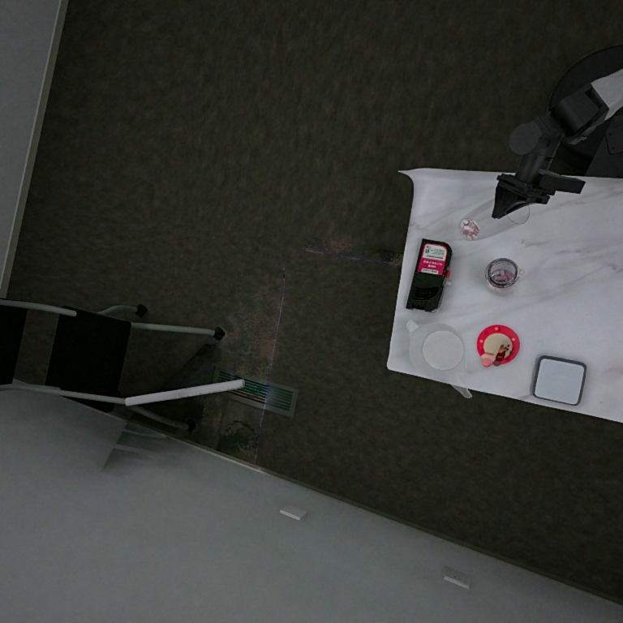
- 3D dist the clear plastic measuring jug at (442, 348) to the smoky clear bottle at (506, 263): 31 cm.
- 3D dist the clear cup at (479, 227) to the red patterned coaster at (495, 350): 39 cm.
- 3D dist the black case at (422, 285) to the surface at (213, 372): 148 cm.
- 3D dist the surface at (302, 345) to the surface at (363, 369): 34 cm.
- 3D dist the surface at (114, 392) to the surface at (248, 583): 119 cm.
